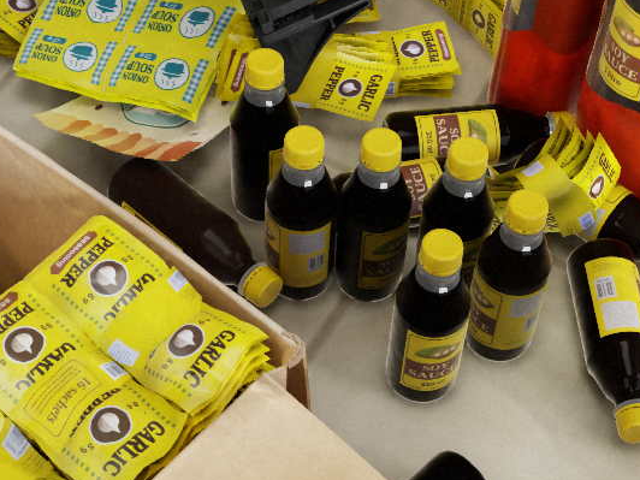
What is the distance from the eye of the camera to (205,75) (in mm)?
1183

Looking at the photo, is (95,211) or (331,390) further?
(331,390)

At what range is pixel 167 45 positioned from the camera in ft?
3.94

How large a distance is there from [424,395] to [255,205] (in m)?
0.23

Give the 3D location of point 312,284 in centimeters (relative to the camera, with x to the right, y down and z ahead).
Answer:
(-0.6, 3.7, 109.2)

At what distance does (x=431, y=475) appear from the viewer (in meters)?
0.95

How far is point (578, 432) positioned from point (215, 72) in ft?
1.45

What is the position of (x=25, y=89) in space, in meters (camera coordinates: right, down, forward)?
(-0.278, -0.143, 1.255)

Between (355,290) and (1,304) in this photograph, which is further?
(355,290)

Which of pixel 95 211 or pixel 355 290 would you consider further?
pixel 355 290

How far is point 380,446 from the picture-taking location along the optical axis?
1.03 metres

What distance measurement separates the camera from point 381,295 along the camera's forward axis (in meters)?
1.10

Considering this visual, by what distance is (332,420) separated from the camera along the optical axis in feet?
3.42

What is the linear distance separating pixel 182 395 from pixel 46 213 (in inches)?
8.63

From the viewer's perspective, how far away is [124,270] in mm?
825

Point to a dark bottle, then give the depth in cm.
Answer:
(307, 197), 101.5 cm

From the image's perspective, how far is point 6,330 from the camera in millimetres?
796

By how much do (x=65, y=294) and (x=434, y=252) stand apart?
10.37 inches
